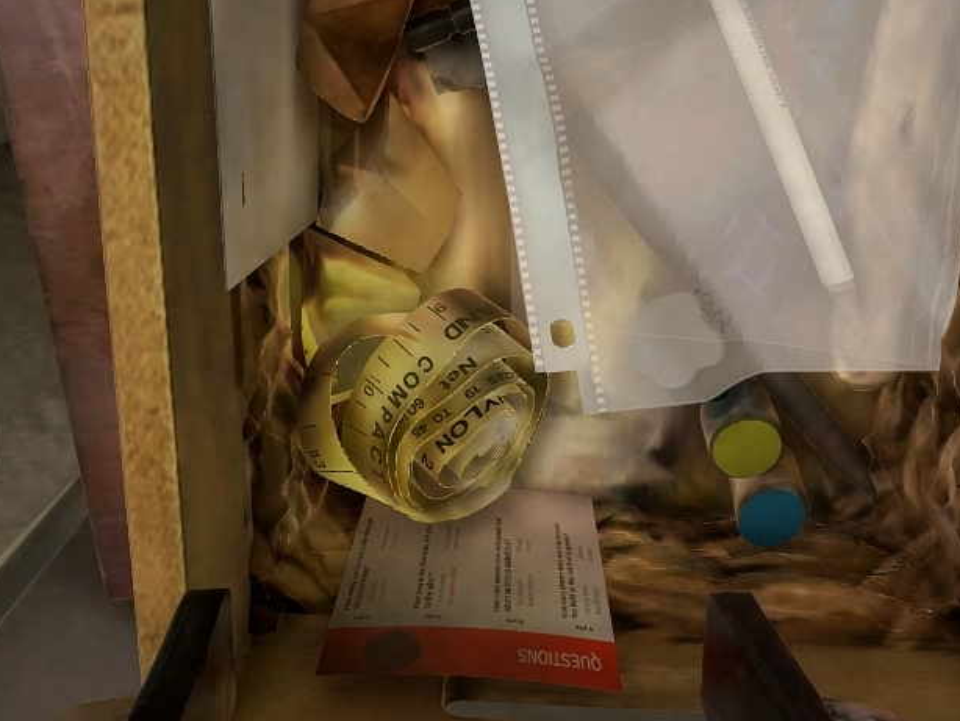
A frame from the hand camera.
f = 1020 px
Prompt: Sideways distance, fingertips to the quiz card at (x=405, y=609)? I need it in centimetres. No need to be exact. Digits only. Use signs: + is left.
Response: 1

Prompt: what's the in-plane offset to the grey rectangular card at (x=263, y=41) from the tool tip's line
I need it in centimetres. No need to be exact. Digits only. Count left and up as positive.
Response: (4, 10)

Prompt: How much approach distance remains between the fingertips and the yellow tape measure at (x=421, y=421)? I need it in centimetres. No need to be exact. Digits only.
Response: 9

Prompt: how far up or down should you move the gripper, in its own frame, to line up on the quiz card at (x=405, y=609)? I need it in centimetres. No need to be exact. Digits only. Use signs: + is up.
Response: -3

